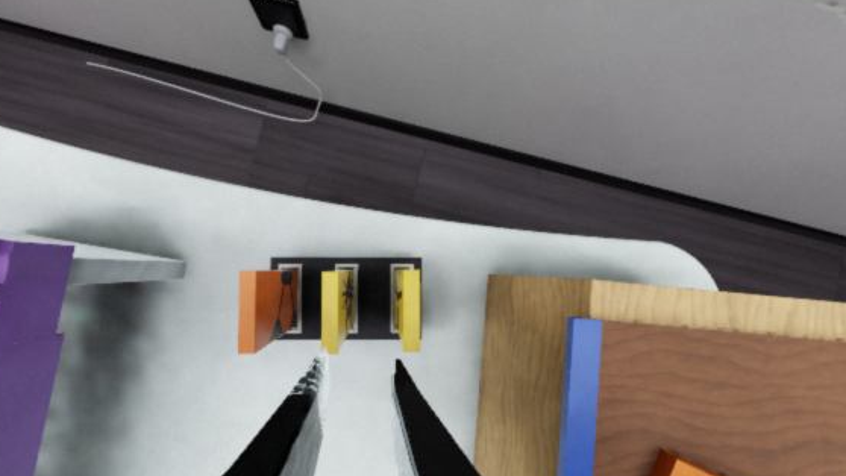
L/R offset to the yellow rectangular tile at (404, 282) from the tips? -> Around 0.7 inches to the right.
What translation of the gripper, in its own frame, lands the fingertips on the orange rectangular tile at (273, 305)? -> Move the gripper 1.8 inches to the left, 0.6 inches down and 2.2 inches forward.
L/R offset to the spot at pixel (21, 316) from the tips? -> Around 4.9 inches to the left.
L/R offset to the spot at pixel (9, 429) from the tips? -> Around 5.2 inches to the left.
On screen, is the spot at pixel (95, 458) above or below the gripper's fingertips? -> In the picture, the spot at pixel (95, 458) is below the gripper's fingertips.
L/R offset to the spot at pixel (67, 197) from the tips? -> Around 8.3 inches to the left.
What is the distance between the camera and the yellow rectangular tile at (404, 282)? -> Roughly 5.5 inches.
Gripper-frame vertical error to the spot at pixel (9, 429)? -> The up/down move of the end effector in its own frame that lines it up with the spot at pixel (9, 429) is 1.4 inches down.
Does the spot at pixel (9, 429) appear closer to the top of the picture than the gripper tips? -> No.
